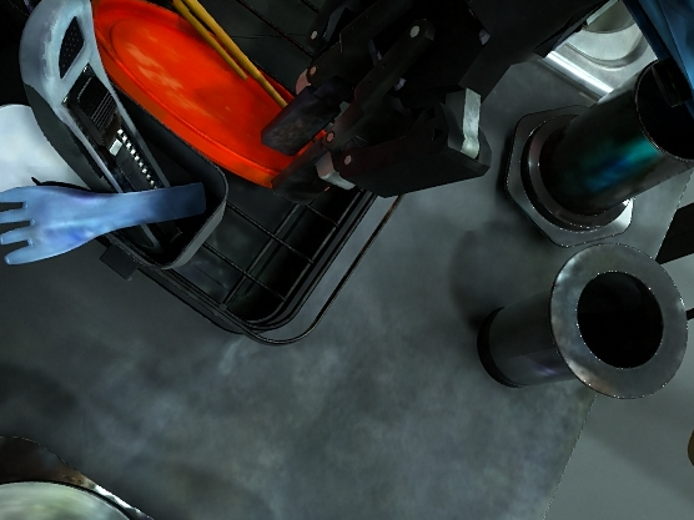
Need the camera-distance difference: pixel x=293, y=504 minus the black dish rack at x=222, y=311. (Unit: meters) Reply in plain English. Along the optical axis, pixel x=293, y=504 lies beyond the black dish rack at x=222, y=311 by 0.113 meters.
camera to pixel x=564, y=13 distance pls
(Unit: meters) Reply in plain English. Pixel x=564, y=13 has a depth from the camera of 0.308 meters.
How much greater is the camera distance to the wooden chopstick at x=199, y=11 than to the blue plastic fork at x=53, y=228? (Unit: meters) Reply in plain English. Along the optical axis, the wooden chopstick at x=199, y=11 lies beyond the blue plastic fork at x=53, y=228 by 0.163 meters.
